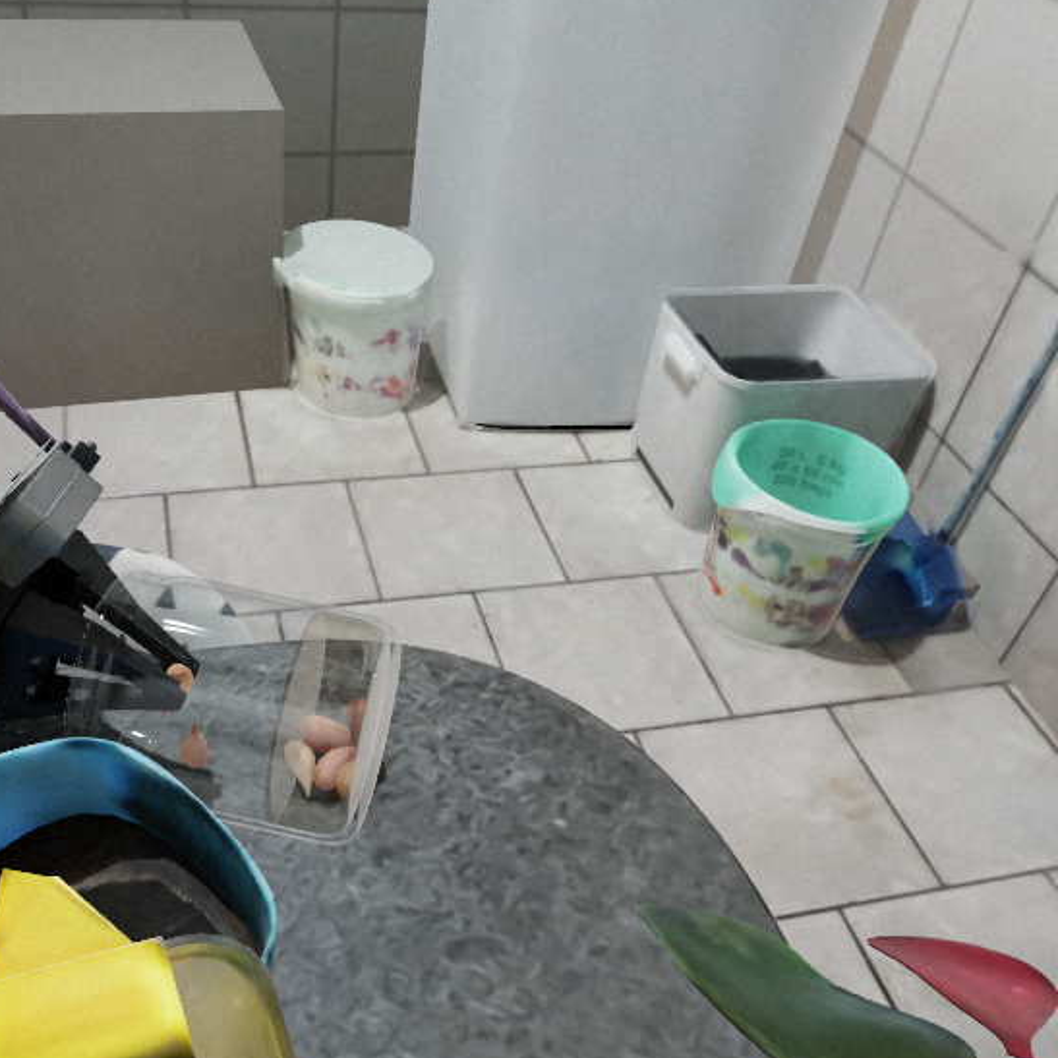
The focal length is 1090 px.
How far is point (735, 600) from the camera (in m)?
1.709
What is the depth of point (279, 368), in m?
2.108
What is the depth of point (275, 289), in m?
1.987
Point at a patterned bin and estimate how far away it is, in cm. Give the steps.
Position in the image: (792, 592)
Edge pixels: (719, 626), (845, 431)
Apparent size = √((845 - 719)² + (626 - 431)²) = 232 px
Real size ≈ 36.6 cm
Depth = focal length · real size / apparent size = 1090 · 36.6 / 232 = 172.0 cm
